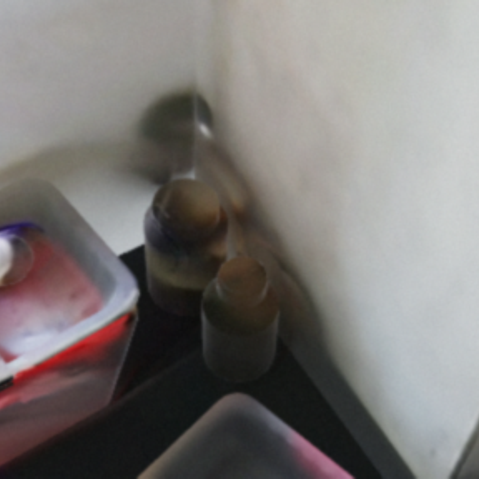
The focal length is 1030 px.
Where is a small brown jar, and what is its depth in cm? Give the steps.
Pixel: (237, 298)
Opposite edges: (202, 319), (277, 319)
Apparent size = 277 - 202 = 75 px
True size ≈ 6.1 cm
Depth = focal length × true size / apparent size = 1030 × 6.1 / 75 = 83.8 cm
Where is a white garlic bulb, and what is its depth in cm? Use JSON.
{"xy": [7, 256], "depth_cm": 73.7}
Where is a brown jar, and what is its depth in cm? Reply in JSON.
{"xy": [182, 296], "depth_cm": 89.5}
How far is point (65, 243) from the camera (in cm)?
75.7
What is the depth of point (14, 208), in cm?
76.2
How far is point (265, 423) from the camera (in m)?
0.810
